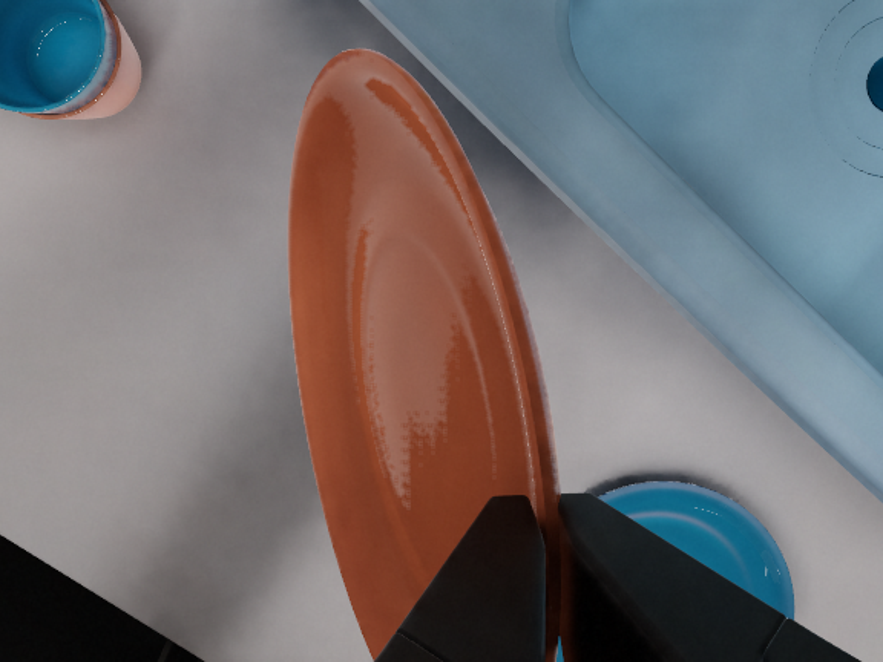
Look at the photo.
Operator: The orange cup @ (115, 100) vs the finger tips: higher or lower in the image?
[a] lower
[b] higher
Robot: b
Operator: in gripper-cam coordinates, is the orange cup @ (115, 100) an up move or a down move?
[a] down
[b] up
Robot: b
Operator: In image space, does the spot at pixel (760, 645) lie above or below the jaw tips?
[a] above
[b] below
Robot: b
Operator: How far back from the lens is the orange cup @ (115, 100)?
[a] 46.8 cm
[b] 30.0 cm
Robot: b
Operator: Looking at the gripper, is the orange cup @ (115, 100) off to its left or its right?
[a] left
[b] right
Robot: a
